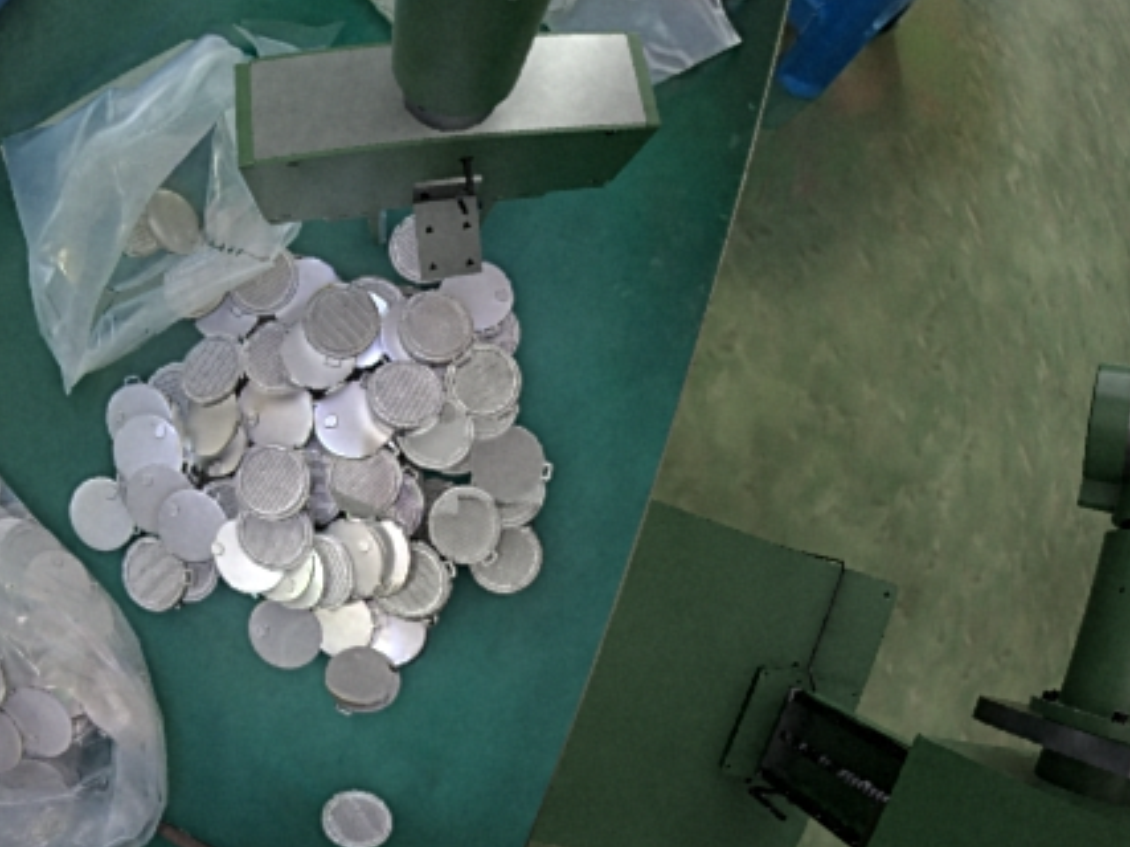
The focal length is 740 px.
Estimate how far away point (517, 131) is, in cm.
25.2
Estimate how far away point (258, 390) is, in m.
0.368
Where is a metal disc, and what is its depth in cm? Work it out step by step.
Position in the image: (504, 575)
Edge pixels: (485, 587), (536, 536)
Size in the image = √((536 - 485)² + (587 - 536)²) = 72 px
Real size ≈ 4.1 cm
Distance = focal length · real size / size in the image = 740 · 4.1 / 72 = 42.1 cm
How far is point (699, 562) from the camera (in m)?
0.956
